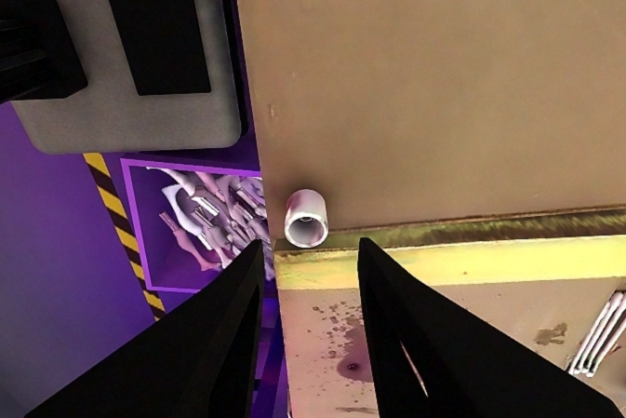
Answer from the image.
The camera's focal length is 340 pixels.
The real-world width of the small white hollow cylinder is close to 0.015 meters.
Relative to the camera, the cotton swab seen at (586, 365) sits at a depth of 0.205 meters.
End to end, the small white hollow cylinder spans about 0.023 meters.
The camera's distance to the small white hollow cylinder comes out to 0.127 meters.
